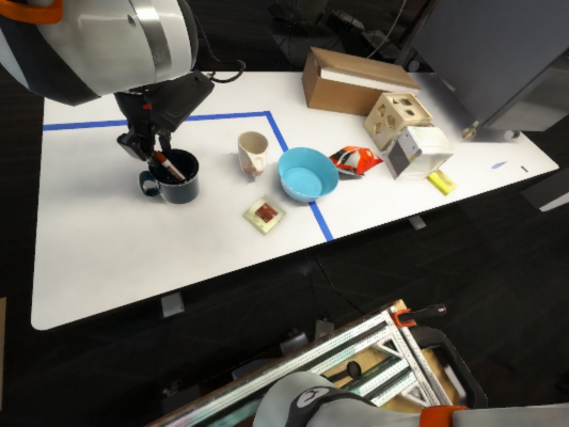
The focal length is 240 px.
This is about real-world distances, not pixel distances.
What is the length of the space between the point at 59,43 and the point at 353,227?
2.078 ft

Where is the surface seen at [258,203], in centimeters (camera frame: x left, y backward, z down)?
(6.6, -62.6, -2.7)

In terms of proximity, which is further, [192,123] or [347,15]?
[347,15]

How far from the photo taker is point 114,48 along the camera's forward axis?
22.4 cm

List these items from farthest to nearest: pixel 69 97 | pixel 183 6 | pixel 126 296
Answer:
pixel 126 296 → pixel 183 6 → pixel 69 97

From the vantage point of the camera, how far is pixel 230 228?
0.58 m

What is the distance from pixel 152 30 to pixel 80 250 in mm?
460

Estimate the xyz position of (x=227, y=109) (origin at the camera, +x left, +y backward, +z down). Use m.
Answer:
(0.190, -0.802, -0.354)

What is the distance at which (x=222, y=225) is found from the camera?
0.58m

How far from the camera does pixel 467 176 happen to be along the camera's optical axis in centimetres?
90.7

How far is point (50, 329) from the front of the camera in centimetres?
41.9

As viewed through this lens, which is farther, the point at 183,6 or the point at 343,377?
the point at 343,377

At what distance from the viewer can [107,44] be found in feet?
0.72

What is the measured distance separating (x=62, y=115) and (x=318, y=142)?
2.433ft

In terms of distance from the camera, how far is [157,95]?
361mm

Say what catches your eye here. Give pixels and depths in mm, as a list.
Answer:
- wooden shape sorter box [390, 124]: 958 mm
- cardboard box [331, 90]: 845 mm
- blue bowl [301, 177]: 714 mm
- snack bag [357, 162]: 708 mm
- container [436, 146]: 712 mm

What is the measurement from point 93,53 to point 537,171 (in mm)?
1548

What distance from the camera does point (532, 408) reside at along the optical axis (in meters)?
0.11
